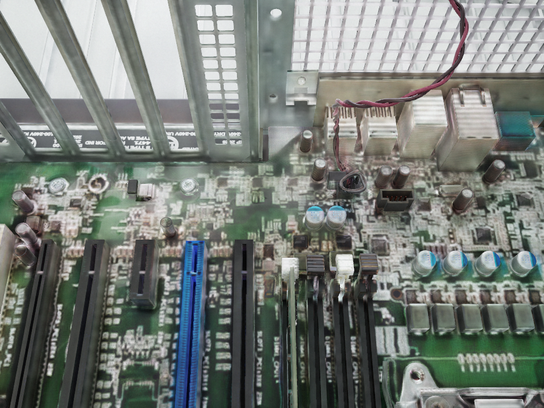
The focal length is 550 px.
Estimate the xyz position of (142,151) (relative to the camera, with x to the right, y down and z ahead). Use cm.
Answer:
(-5.8, -2.4, 24.9)

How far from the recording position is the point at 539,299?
0.747ft

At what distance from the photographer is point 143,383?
8.33 inches

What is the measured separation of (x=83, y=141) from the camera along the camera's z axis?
26.3 centimetres

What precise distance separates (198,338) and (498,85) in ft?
0.54

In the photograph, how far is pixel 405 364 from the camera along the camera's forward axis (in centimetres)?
21.6

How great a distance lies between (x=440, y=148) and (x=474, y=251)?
0.05 m

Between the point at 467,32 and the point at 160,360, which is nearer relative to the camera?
the point at 467,32

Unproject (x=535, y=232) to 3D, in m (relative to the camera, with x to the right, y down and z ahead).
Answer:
(0.115, 0.012, 0.241)

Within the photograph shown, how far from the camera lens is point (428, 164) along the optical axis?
255 millimetres

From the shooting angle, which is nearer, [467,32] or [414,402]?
[467,32]

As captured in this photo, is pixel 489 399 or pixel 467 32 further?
pixel 489 399

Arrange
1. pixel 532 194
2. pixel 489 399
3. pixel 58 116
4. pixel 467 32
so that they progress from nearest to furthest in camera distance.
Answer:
pixel 467 32, pixel 489 399, pixel 58 116, pixel 532 194

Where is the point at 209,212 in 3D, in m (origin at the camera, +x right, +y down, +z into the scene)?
(-0.028, 0.004, 0.243)

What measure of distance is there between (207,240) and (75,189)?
6.5cm

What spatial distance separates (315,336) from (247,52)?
0.11 metres

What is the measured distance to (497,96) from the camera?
0.24 meters

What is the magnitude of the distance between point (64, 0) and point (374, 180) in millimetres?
229

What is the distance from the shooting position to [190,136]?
0.868ft

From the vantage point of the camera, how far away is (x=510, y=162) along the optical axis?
0.26 metres

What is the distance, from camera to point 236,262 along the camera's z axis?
222 mm

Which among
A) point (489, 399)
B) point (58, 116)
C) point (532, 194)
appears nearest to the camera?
point (489, 399)

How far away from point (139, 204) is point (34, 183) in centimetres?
4.9
